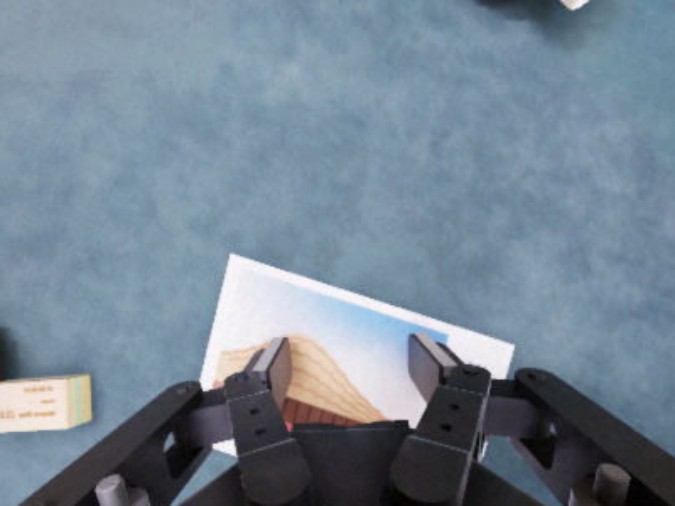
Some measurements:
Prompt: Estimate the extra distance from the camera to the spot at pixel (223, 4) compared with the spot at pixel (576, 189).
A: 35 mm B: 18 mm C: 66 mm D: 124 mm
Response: A

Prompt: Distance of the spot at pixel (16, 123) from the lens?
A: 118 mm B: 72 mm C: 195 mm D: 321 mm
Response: C

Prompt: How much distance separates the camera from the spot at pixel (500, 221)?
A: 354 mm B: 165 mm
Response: B

